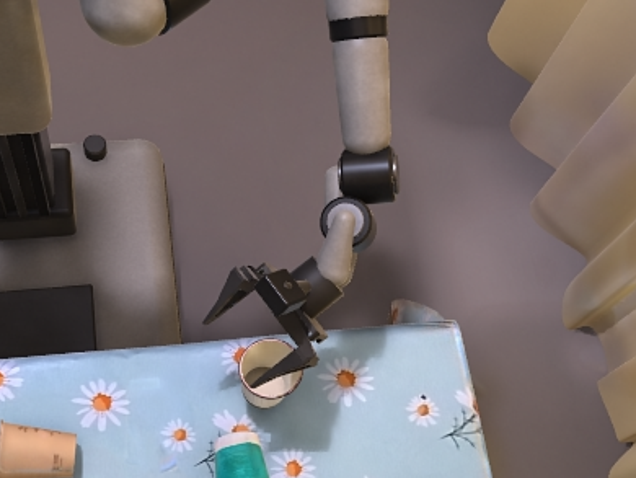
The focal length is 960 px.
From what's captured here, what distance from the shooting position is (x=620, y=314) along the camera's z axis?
5.904 ft

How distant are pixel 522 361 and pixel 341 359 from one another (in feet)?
2.272

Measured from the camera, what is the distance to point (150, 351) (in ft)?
4.018

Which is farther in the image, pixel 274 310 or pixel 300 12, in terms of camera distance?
pixel 300 12

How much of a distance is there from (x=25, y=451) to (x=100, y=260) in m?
0.552

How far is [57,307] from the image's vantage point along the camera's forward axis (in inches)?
60.53

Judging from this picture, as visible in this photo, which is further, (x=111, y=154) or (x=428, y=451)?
(x=111, y=154)

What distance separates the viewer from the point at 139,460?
1160mm

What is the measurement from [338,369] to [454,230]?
2.474 feet

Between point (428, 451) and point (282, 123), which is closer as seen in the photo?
point (428, 451)

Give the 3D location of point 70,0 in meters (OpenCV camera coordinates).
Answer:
(-0.526, -0.507, 2.025)

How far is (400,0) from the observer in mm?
2157

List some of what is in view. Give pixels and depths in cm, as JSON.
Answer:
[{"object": "brown paper cup", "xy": [22, 460], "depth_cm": 107.8}, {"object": "white paper cup", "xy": [245, 467], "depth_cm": 111.3}]

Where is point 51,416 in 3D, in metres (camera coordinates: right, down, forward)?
(-0.330, 0.220, 1.164)

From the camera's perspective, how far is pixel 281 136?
196.7 cm

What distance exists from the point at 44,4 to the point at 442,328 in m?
1.203

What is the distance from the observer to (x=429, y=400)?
1.251m

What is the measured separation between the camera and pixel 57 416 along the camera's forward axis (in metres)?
1.165
